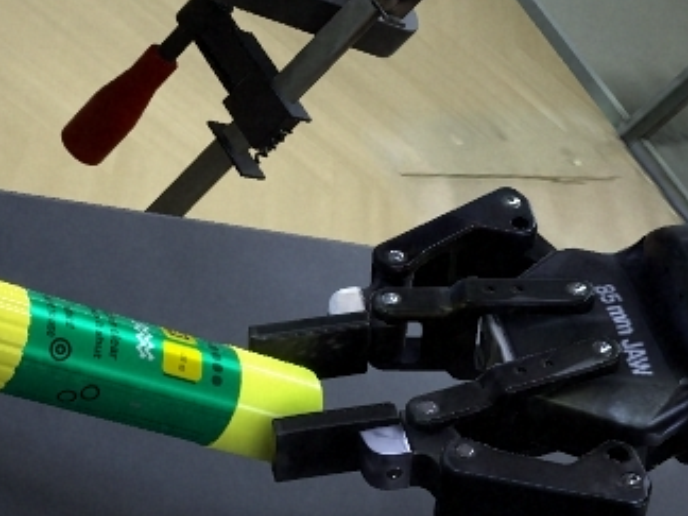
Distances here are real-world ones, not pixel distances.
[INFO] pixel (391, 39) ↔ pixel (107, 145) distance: 17.3 centimeters.
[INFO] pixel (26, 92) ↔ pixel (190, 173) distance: 133.5 centimeters.
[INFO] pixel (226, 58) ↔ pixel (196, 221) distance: 28.7 centimeters.
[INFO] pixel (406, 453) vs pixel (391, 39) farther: Pixel (391, 39).
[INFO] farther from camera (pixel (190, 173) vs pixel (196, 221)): Pixel (190, 173).
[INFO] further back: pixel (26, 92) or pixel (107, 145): Pixel (26, 92).
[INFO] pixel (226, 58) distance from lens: 100.8 centimeters.
